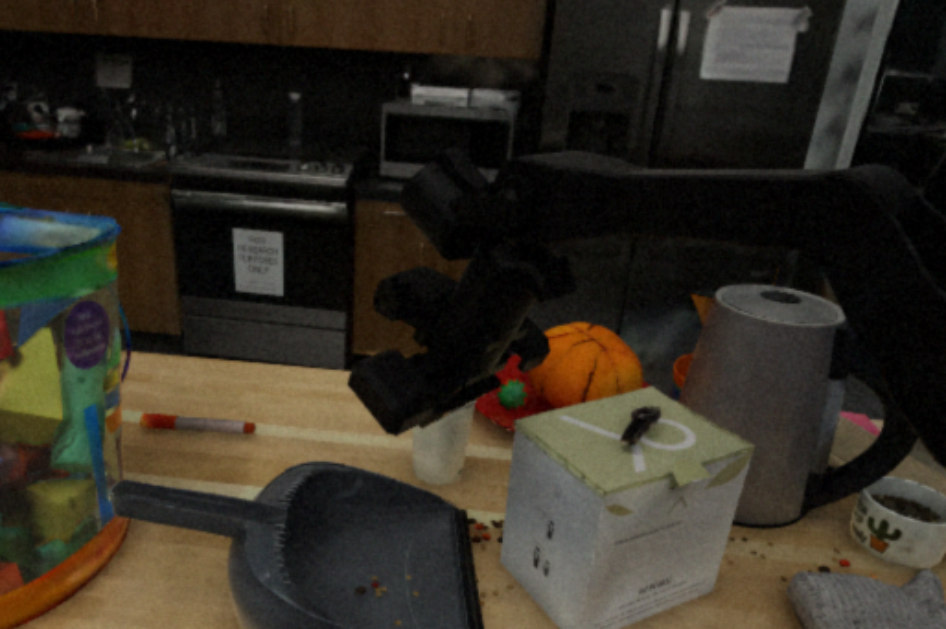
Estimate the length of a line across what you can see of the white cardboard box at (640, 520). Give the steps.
Physical size ≈ 18.9 cm
Edges: (506, 508), (730, 528)
Size in the image = √((730 − 506)² + (528 − 508)²) = 225 px
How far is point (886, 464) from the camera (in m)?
0.690
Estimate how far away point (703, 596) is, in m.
0.648
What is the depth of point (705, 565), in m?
0.629
